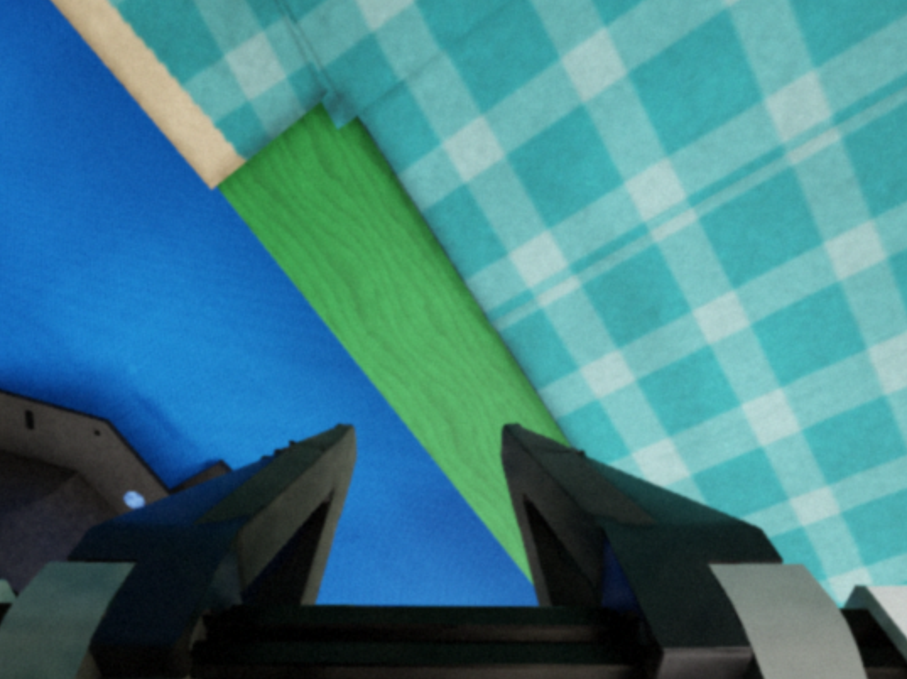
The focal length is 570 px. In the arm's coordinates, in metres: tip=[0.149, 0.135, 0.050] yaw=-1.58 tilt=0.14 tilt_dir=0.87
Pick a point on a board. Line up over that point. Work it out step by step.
Board: at (428, 338)
Spot straight below the gripper: (446, 355)
Offset right in the image: about -0.007 m
Offset up in the image: about 0.006 m
Image right, in the arm's axes = (cos(yaw), sin(yaw)) = (cos(-1.58), sin(-1.58)) = (-0.009, -1.000)
Image up, in the arm's axes = (-sin(yaw), cos(yaw)) = (1.000, -0.009)
Move = offset right * image right + offset up * image up = -0.007 * (-0.009, -1.000) + 0.006 * (1.000, -0.009) = (0.006, 0.007) m
New position = tip + move = (0.149, 0.135) + (0.006, 0.007) = (0.155, 0.142) m
Distance to move = sqrt(0.006^2 + 0.007^2) = 0.009 m
Lined up before the move (within 0.02 m)? 0.009 < 0.02, so yes
